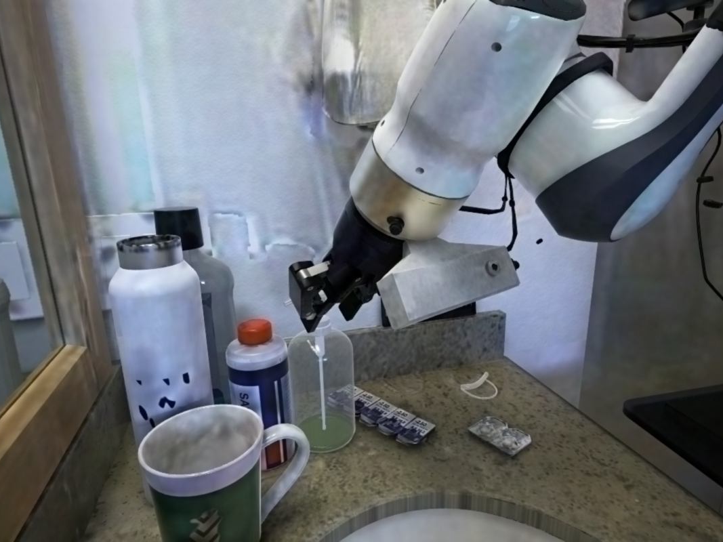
### camera to the blister strip located at (407, 434) distance pls
Report lengths in millimetres. Reply in plain English.
Its depth is about 505 millimeters.

### whats closer to the camera the mug located at (209, 449) or the surface at (527, 26)
Reply in plain English.
the surface at (527, 26)

### For the surface at (652, 522) and the surface at (452, 335), which is farther from the camera? Reply in plain English.
It would be the surface at (452, 335).

### Estimate how far the white tall bottle located at (152, 352) lies from the mug located at (209, 449) in the physical scene. Report lengths in millimetres. Reply in plain English.
My estimate is 100 millimeters.

### Distance of the white tall bottle located at (152, 352) from the lens? Report lengths in millimetres. Reply in plain English.
Depth: 383 millimeters.

### is the surface at (434, 83) behind the surface at (417, 429) depth-wise
no

